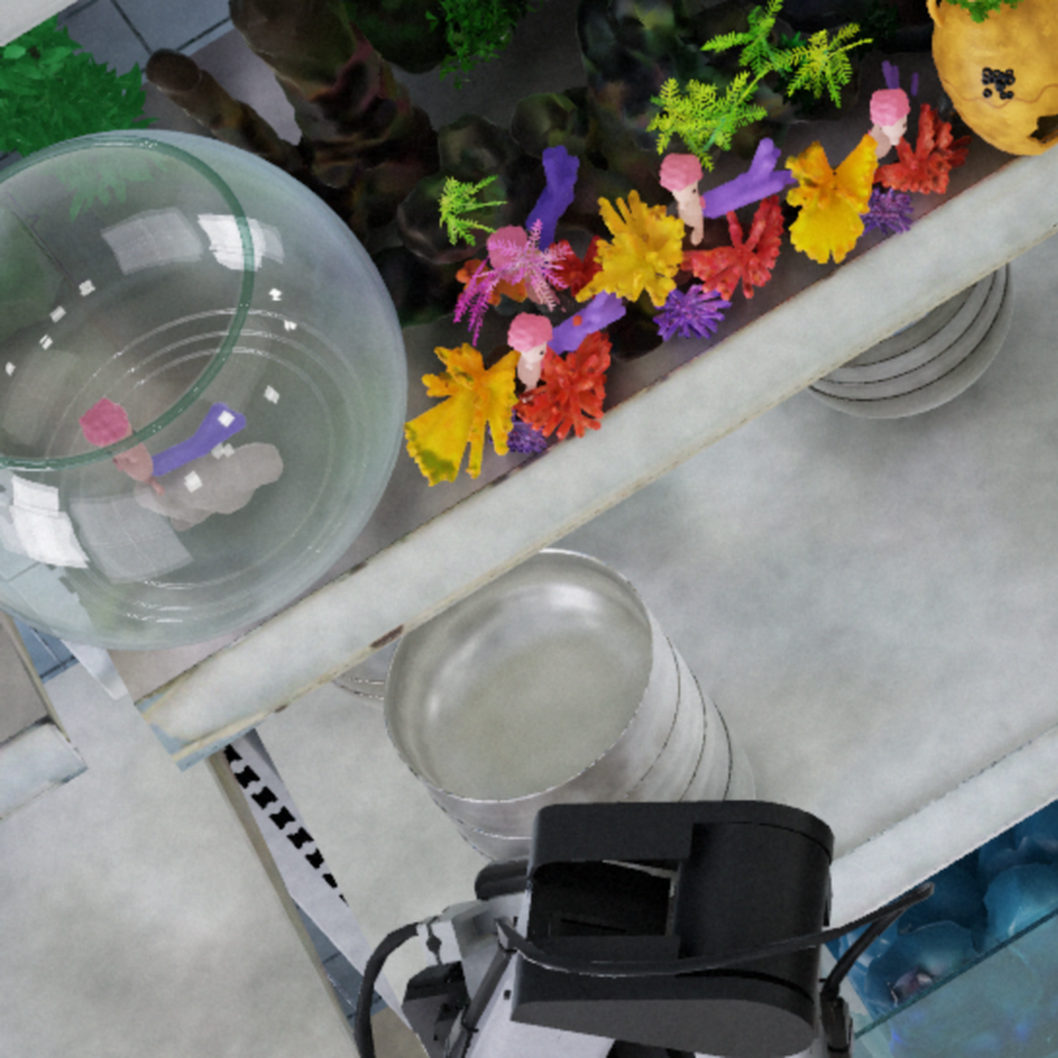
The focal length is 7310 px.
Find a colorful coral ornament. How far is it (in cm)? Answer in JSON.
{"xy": [855, 196], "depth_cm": 315.0}
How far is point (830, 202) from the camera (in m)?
3.160
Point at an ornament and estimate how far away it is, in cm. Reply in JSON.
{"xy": [539, 272], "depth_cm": 317.4}
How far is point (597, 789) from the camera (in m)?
3.339
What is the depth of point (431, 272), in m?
3.210
